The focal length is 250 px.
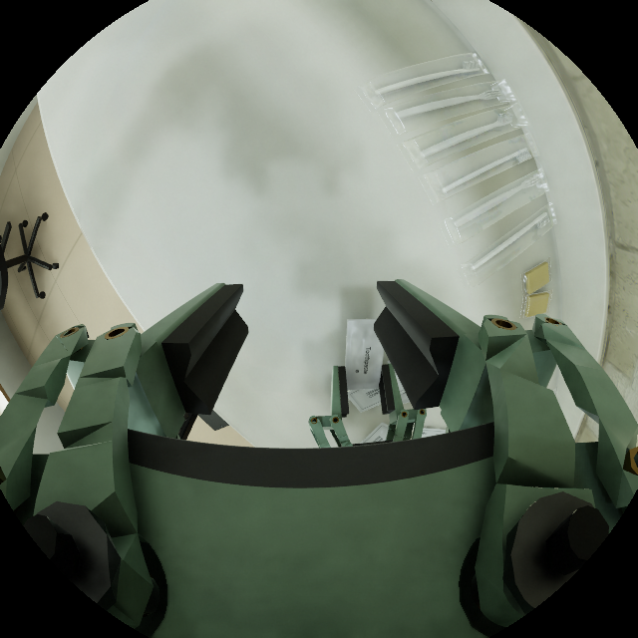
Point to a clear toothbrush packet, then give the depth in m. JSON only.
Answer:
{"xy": [401, 83], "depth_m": 0.168}

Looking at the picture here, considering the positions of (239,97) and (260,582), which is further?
(239,97)

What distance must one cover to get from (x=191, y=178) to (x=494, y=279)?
0.386m

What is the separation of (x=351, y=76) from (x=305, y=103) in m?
0.063

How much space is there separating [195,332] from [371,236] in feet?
0.754

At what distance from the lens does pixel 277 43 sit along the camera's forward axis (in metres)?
0.151

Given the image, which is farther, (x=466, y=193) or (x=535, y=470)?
(x=466, y=193)

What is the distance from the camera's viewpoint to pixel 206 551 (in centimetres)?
1.2

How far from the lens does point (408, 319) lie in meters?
0.064

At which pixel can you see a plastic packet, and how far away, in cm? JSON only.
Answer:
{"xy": [538, 305], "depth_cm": 27.7}

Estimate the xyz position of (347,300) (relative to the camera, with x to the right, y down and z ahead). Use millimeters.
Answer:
(32, -20, 275)

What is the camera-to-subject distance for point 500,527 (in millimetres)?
10

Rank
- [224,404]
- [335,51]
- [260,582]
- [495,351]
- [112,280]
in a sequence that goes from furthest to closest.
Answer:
[224,404] > [112,280] > [335,51] > [495,351] > [260,582]

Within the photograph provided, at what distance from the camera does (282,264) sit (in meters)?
0.256

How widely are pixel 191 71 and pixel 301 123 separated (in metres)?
0.161

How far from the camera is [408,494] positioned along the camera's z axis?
0.018m

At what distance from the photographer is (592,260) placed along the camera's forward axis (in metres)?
0.186

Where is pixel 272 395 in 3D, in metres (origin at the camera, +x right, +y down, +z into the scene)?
(-0.063, 0.103, 0.323)

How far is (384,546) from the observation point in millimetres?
14
